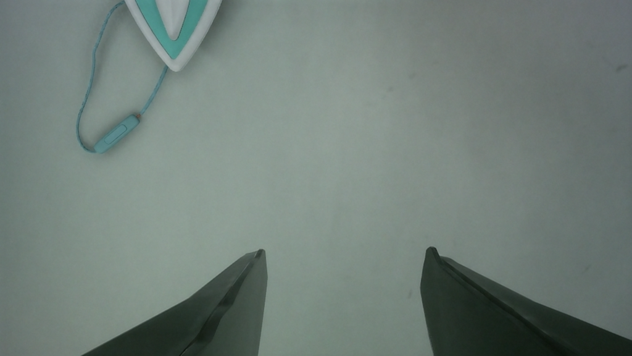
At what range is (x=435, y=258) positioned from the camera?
0.104 metres

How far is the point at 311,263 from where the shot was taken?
260 mm

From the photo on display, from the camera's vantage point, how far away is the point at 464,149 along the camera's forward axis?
25.8 cm

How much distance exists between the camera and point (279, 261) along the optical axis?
258 mm

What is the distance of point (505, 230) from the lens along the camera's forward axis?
0.883 feet

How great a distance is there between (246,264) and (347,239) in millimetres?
167

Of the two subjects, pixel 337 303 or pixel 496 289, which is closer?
pixel 496 289

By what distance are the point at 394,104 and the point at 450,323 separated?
17.2cm

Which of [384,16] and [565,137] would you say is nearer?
[384,16]

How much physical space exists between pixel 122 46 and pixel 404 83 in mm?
155

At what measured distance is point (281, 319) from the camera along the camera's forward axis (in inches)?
10.38

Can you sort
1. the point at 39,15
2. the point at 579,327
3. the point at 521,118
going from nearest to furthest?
1. the point at 579,327
2. the point at 39,15
3. the point at 521,118

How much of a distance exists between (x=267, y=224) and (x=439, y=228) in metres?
0.105

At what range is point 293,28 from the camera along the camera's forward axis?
0.776ft

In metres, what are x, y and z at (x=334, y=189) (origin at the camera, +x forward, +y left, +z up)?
(0.254, -0.011, -0.007)

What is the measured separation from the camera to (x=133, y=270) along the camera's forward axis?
0.250 meters

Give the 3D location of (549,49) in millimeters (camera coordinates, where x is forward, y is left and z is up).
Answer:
(253, -137, 75)
